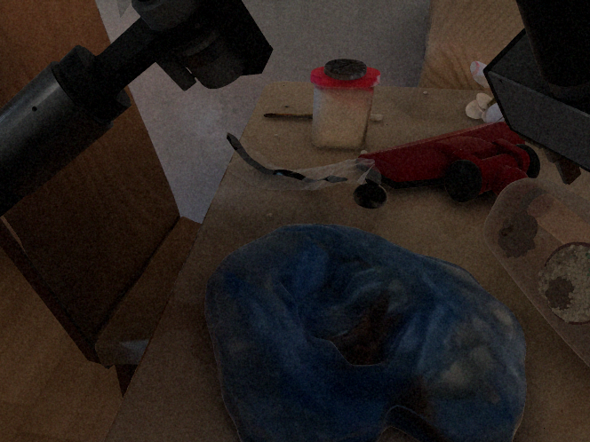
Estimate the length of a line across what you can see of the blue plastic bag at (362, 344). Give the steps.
Physical size ≈ 28.0 cm
Edges: (214, 351), (524, 337)
Size in pixels = √((524 - 214)² + (351 - 337)²) = 310 px
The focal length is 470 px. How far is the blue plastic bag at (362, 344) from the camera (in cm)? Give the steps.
Distance = focal length · physical size / size in pixels = 470 · 28.0 / 310 = 42.5 cm
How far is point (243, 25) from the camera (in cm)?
46.9
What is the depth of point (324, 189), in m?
0.67
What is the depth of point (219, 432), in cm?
39.9
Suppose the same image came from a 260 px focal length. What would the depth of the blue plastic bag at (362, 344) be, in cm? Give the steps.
Distance = focal length · physical size / size in pixels = 260 · 28.0 / 310 = 23.5 cm
